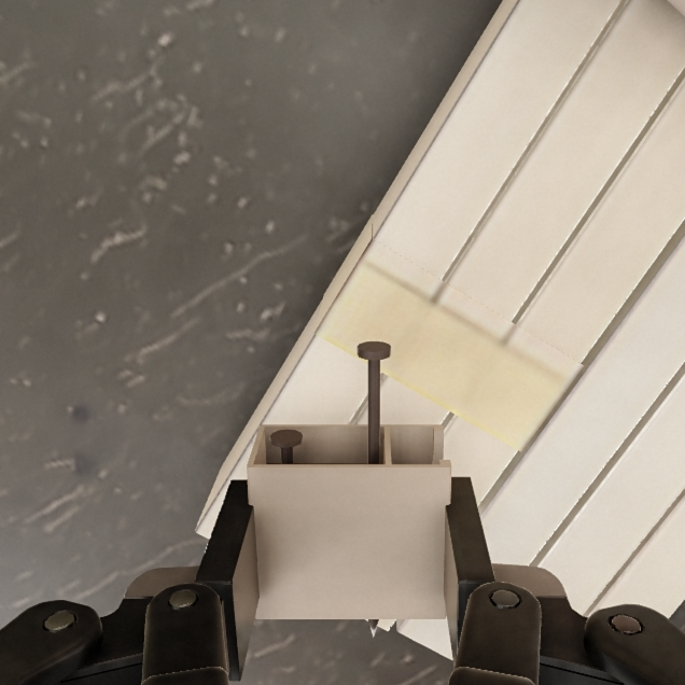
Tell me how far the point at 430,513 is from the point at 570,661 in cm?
4.5

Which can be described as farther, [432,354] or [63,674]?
[432,354]

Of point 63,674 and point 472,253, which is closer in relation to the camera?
point 63,674

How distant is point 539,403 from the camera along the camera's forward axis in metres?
0.20

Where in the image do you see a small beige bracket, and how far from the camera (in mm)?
(315, 518), 160 mm

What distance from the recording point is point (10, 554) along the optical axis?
0.900 ft

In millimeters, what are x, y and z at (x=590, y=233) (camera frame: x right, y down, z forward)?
(62, -27, 192)

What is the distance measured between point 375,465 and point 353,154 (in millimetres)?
108

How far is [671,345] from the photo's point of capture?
0.20 meters

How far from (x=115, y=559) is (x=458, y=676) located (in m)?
0.20

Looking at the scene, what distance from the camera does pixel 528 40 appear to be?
179 millimetres

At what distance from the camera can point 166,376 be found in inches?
9.92

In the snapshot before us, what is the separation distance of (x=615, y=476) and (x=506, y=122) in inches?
3.93

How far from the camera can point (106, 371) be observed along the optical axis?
252mm

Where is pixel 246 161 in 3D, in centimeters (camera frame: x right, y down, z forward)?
(-2.8, -5.4, 23.1)

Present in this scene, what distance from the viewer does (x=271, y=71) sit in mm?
223

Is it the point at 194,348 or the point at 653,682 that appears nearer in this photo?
the point at 653,682

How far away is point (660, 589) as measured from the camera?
22.2cm
